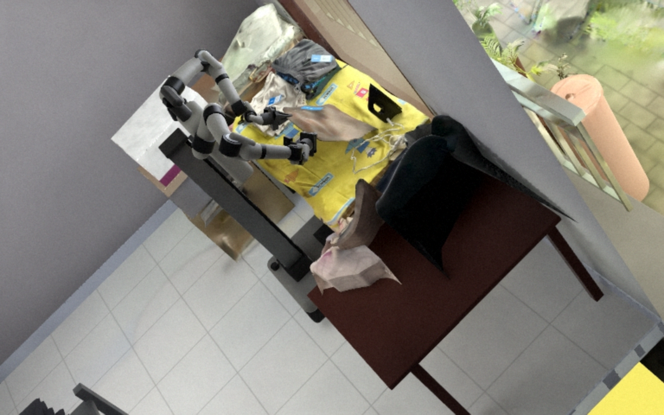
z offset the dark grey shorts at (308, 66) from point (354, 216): 2.5ft
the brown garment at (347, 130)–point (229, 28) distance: 5.8ft
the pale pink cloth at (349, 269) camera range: 13.5ft
